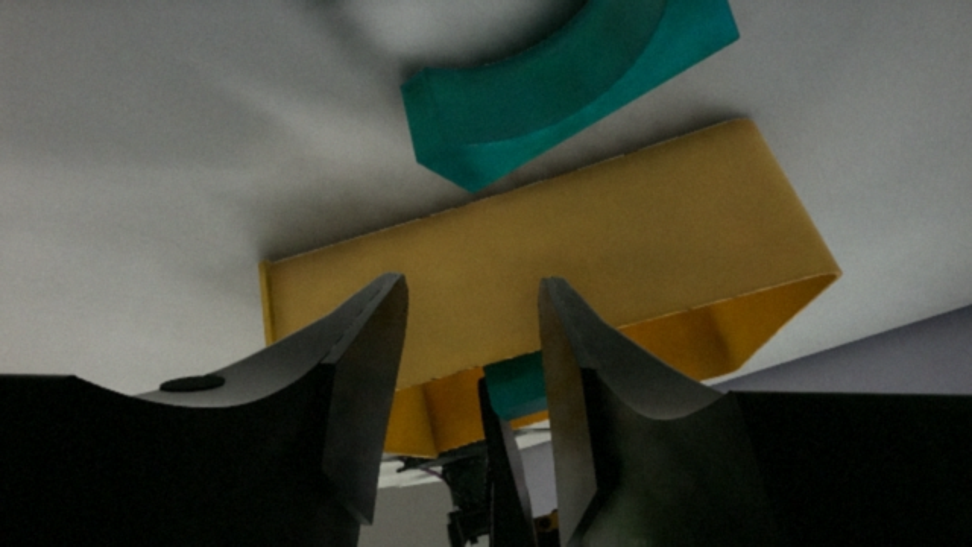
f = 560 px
Is the teal block near x=476, y=110 inside 20 millimetres of the manipulator's finger tips?
nope
Robot, how far are your fingertips from point x=608, y=242? Write numbers in words.
sixty-six millimetres
Would the tool's pointing direction hit within 43 millimetres of point x=277, y=139?
nope
Is point x=892, y=56 left or right of the gripper, and by how much? Write numbers in words.
one hundred thirty-six millimetres right
Determine the axial distance between the fingertips and point x=277, y=139. Write numbers in words.
thirty-four millimetres
Quick check: fingertips to point x=892, y=56, along the approach axis, how far? Write numbers in words.
eighty-seven millimetres
